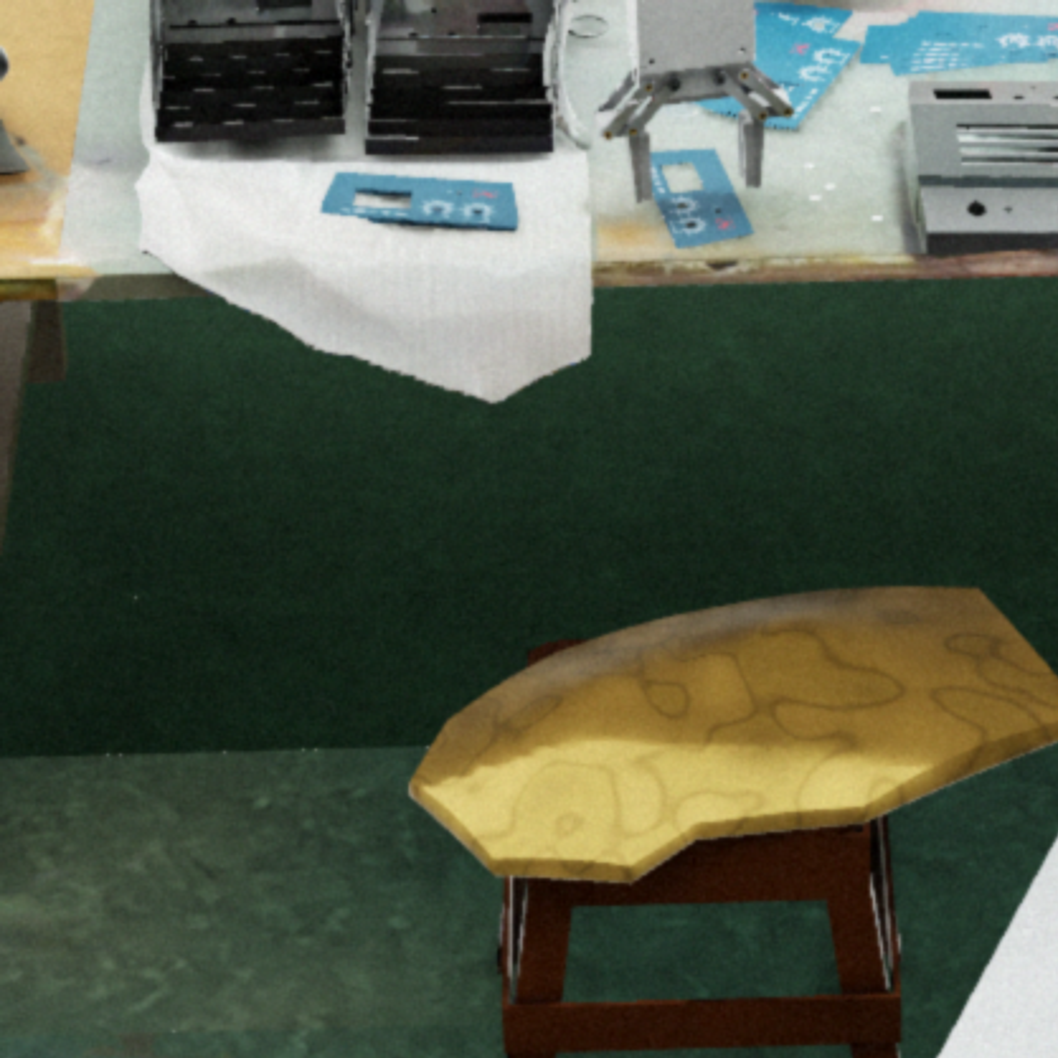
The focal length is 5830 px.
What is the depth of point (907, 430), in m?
5.594
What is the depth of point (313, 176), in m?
4.452
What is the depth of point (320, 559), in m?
5.417
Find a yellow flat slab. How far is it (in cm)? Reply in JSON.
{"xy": [856, 678], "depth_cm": 454.9}
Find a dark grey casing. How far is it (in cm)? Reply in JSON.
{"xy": [985, 186], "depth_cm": 440.3}
